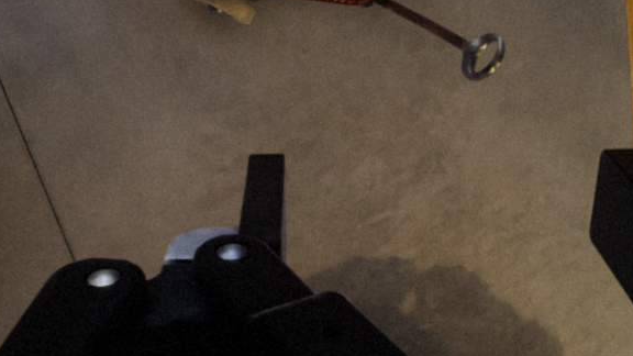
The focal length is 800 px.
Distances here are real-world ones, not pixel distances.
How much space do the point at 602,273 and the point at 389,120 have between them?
0.442 ft

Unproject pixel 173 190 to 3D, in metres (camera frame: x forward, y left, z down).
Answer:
(0.248, 0.044, 0.004)

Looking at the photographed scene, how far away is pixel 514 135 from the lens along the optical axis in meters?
0.30

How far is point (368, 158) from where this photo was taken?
276mm

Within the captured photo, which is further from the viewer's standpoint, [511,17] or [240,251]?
[511,17]

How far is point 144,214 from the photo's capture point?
24.6 cm

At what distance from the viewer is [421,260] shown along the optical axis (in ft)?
0.98

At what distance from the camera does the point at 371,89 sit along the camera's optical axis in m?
0.27

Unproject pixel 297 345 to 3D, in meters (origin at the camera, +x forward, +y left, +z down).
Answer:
(0.093, 0.002, 0.019)

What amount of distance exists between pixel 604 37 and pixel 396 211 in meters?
0.11

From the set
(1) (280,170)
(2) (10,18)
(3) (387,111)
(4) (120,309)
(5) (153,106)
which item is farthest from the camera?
(3) (387,111)

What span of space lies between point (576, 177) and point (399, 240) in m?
0.08

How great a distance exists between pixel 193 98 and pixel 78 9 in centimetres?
4.2

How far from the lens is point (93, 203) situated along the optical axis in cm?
23.8

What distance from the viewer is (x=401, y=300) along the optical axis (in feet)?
0.99

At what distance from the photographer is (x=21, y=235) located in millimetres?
232

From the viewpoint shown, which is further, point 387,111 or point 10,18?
point 387,111

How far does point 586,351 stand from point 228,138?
20.1 centimetres

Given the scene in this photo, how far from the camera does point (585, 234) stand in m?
0.33

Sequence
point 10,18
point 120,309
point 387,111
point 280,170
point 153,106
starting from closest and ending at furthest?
point 120,309 → point 280,170 → point 10,18 → point 153,106 → point 387,111

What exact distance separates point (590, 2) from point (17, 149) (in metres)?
0.21

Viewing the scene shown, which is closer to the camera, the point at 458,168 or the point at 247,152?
the point at 247,152

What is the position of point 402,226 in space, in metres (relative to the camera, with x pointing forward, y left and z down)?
(0.291, -0.031, 0.018)
